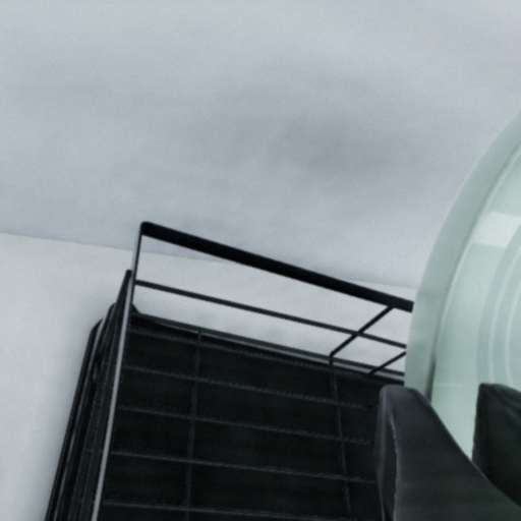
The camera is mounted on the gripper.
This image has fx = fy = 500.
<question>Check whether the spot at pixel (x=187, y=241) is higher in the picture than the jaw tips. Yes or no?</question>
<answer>Yes.</answer>
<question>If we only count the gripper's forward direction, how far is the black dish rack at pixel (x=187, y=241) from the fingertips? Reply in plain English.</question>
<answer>Still 199 mm.</answer>
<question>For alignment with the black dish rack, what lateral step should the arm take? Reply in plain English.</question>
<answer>81 mm left, roughly.</answer>
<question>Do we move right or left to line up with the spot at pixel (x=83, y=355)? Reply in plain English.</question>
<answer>Easy: left.</answer>
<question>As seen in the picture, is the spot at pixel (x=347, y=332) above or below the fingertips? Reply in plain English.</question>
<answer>In the picture, the spot at pixel (x=347, y=332) is above the fingertips.</answer>
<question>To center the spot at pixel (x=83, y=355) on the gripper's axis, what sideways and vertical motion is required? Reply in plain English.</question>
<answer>You'd move 164 mm left and 96 mm down.</answer>
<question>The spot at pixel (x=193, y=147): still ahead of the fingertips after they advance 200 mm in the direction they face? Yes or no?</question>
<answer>Yes</answer>
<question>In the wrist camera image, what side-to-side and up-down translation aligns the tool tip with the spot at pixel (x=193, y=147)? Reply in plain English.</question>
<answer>Adjust 81 mm left and 51 mm up.</answer>
